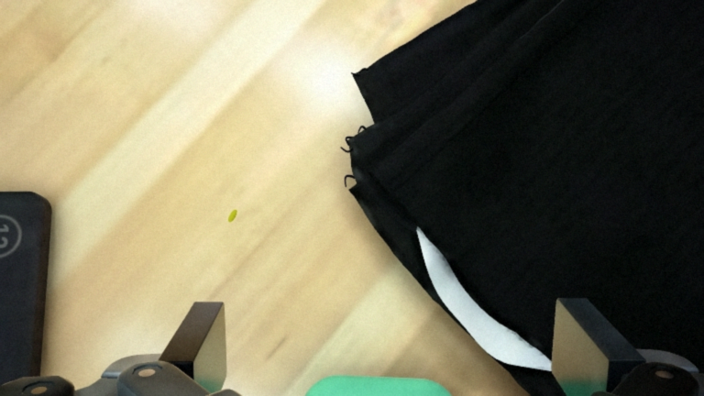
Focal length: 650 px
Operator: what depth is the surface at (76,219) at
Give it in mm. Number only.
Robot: 293
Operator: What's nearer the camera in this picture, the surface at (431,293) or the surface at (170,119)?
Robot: surface at (431,293)
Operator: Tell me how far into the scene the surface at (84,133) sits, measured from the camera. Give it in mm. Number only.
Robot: 303
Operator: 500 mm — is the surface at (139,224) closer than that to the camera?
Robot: Yes.
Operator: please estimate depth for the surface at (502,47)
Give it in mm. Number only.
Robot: 278
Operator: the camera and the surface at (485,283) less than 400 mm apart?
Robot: Yes.
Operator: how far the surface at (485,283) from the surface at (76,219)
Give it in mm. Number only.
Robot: 181
